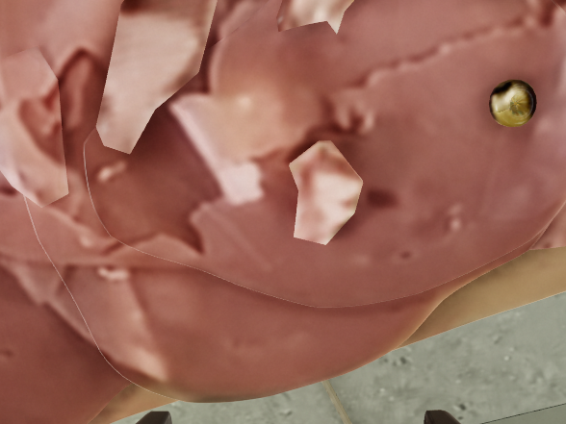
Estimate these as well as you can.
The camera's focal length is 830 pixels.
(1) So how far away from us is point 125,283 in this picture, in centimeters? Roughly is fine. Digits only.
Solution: 23
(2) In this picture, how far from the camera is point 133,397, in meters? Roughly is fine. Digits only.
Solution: 0.25
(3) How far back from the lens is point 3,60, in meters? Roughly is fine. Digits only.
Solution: 0.20
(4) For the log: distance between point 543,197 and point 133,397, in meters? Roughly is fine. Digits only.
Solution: 0.13
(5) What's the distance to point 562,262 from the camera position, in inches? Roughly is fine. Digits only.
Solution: 9
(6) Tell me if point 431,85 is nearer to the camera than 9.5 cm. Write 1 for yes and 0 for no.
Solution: 0
